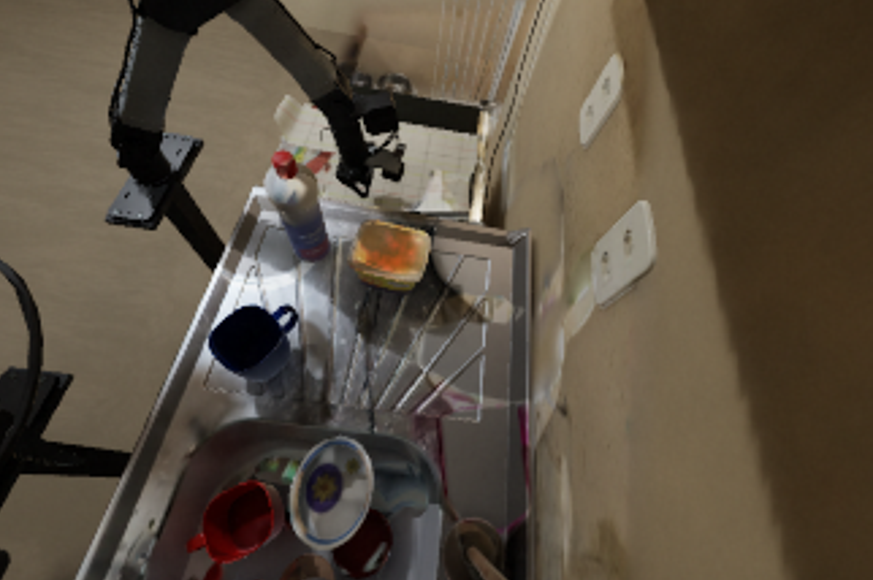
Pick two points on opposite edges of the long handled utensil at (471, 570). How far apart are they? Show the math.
Actual size ≈ 7.2 cm
Endpoints: (447, 579), (503, 560)
Size in the image = √((503 - 447)² + (579 - 560)²) = 59 px
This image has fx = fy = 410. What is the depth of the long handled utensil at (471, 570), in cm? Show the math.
Depth = focal length × actual size / size in the image = 410 × 7.2 / 59 = 50.0 cm
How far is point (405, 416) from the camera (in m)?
0.625
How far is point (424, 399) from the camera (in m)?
0.642
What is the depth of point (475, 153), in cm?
105.9
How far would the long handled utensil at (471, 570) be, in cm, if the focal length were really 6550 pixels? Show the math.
Depth = focal length × actual size / size in the image = 6550 × 7.2 / 59 = 799.3 cm
